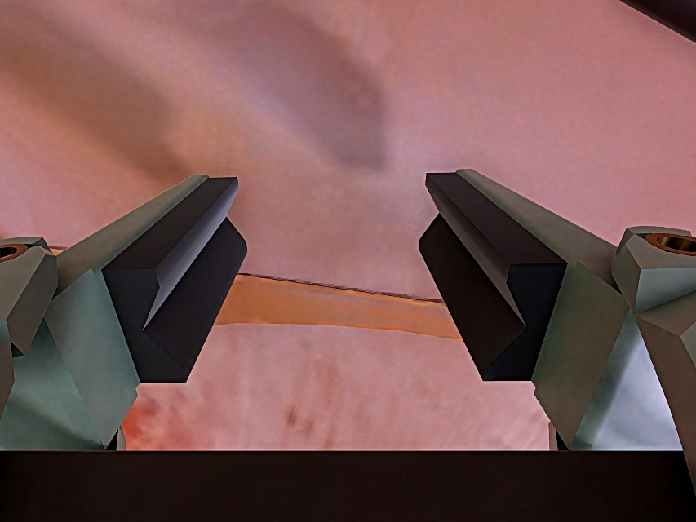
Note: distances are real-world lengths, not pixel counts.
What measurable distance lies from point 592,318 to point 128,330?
0.06 metres

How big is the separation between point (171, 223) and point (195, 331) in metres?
0.02

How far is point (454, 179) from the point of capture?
8.8 cm

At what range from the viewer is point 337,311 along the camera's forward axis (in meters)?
0.13

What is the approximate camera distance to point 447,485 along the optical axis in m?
0.02

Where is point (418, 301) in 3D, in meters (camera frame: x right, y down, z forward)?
(0.024, 0.014, 0.132)

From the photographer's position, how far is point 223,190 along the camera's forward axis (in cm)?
8.1

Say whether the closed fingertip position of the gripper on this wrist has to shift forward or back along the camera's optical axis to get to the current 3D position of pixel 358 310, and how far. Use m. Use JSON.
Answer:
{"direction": "forward", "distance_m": 0.032}

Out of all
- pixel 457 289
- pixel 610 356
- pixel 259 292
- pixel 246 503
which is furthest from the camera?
pixel 259 292

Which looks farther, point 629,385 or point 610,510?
point 629,385

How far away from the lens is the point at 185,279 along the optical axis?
68 mm

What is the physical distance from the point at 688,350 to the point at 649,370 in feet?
0.07

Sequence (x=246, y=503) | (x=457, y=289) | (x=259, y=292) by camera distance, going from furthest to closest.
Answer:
1. (x=259, y=292)
2. (x=457, y=289)
3. (x=246, y=503)

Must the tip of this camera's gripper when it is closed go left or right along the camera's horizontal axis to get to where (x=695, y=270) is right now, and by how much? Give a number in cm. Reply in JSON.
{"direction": "right", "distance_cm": 3.8}

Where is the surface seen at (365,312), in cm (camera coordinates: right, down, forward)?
(0.6, 1.9, 13.3)

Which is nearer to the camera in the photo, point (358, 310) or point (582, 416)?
point (582, 416)

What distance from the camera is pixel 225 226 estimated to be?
3.69 inches

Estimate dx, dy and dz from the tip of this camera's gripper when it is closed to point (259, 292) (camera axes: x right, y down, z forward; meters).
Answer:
(-0.027, 0.025, 0.027)

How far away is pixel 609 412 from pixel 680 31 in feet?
0.33

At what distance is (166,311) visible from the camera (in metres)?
0.06

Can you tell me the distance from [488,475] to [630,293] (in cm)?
2.7

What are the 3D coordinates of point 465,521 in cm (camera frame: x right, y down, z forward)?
(0.6, 1.4, 2.1)

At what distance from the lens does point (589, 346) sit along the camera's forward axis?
0.05 metres

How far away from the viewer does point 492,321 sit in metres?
0.06

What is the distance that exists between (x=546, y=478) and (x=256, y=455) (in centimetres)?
1.8

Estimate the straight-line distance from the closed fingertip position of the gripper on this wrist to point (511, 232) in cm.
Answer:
5.1

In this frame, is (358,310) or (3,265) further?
(358,310)
